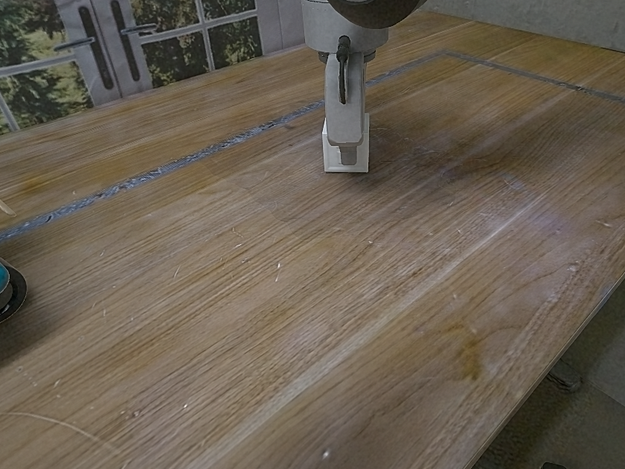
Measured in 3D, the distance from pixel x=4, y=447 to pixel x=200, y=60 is twenty-seven inches.
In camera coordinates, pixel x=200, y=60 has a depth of thirty-two inches.
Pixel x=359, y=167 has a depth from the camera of twenty-one inches.
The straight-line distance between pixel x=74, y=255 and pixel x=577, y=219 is twenty inches.
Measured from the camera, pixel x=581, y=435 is forty-three inches away.
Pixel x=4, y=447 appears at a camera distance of twelve inches.
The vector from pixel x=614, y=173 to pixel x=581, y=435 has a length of thirty-six inches.
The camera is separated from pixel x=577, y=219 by seventeen inches.
